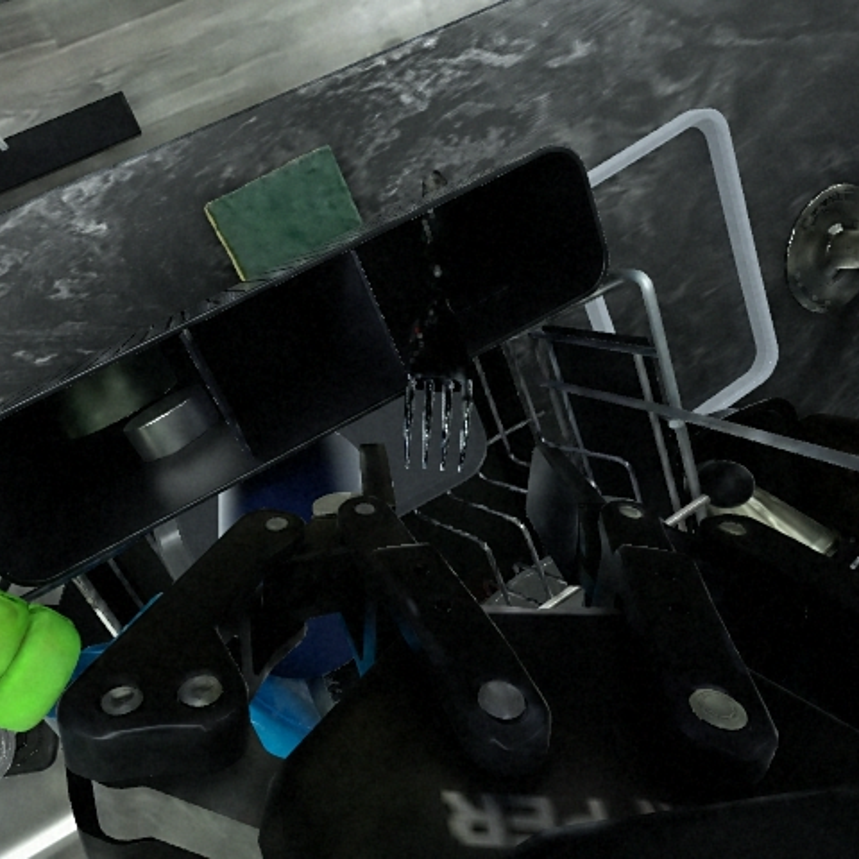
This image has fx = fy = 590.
Do the fingers need to come up or go down in the wrist cam's view to aim at the fork?
A) down B) up
B
right shift needed to reach the point at 552,430?
A) No B) Yes
B
Distance from the jaw tips to the fork along the approach axis?
A) 12.3 cm B) 1.8 cm C) 3.4 cm D) 6.4 cm
D
